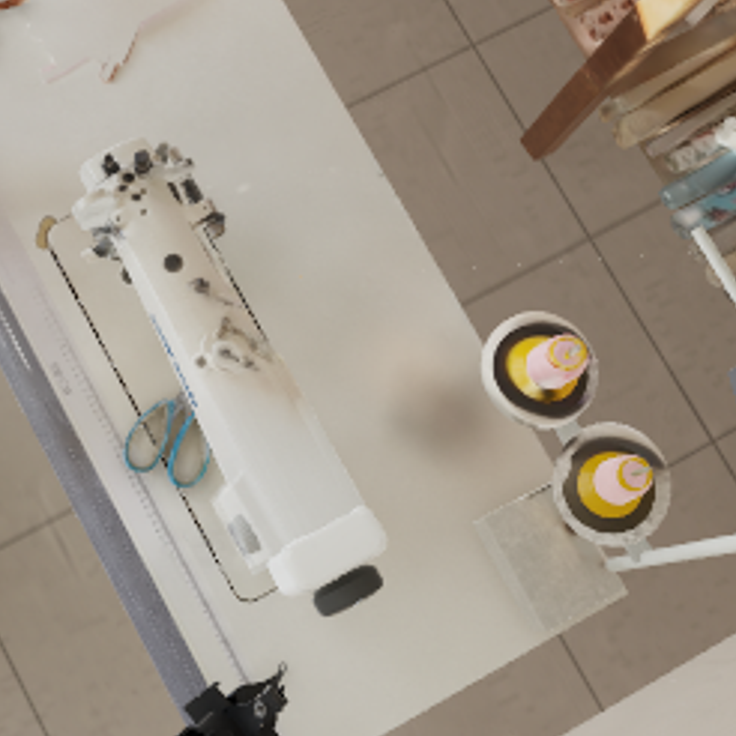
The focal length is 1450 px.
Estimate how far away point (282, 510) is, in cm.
151.7
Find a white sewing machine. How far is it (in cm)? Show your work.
Location: (160, 255)
Edges: (96, 155), (324, 582)
Size in pixels = √((324 − 96)² + (582 − 155)²) = 484 px
Physical size ≈ 52.0 cm
Depth = focal length × physical size ÷ size in pixels = 1450 × 52.0 ÷ 484 = 155.8 cm
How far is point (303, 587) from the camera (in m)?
1.50
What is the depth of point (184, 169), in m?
1.60
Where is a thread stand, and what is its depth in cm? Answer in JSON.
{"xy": [566, 426], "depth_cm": 161.5}
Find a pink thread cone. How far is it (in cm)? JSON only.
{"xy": [540, 372], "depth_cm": 155.1}
